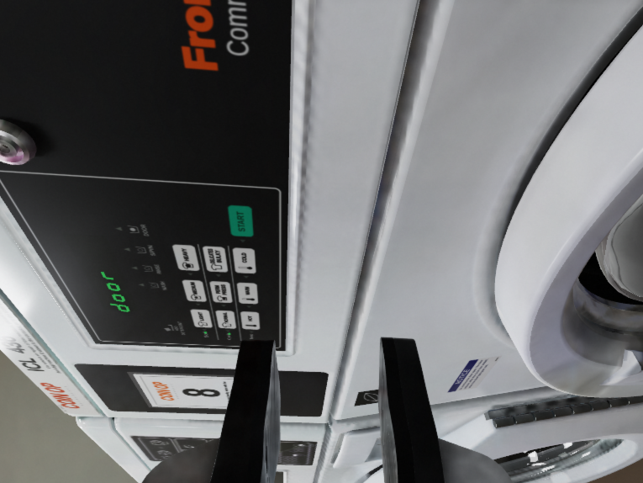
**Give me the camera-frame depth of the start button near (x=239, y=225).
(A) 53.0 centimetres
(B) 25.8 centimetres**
(B) 25.8 centimetres

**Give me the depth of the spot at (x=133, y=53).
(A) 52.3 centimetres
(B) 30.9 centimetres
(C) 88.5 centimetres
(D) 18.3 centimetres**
(D) 18.3 centimetres

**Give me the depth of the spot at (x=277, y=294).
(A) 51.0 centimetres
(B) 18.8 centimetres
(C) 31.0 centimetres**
(C) 31.0 centimetres

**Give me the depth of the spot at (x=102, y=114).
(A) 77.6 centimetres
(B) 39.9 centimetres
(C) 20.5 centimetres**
(C) 20.5 centimetres

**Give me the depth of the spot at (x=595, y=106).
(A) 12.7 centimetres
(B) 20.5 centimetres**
(B) 20.5 centimetres

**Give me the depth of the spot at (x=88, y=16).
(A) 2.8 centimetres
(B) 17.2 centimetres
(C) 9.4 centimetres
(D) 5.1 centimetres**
(B) 17.2 centimetres

